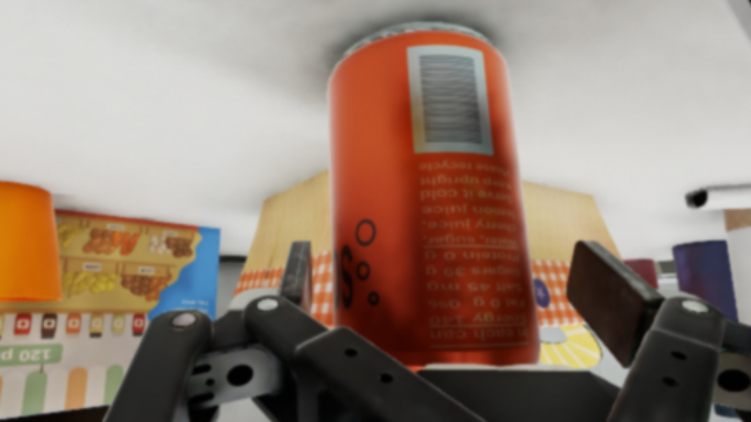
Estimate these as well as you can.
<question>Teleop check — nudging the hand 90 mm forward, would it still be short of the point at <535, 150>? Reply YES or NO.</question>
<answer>YES</answer>
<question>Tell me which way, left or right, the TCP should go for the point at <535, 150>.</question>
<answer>Hmm, right.</answer>
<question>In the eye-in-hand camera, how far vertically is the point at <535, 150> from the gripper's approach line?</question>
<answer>Offset is 8 mm up.</answer>
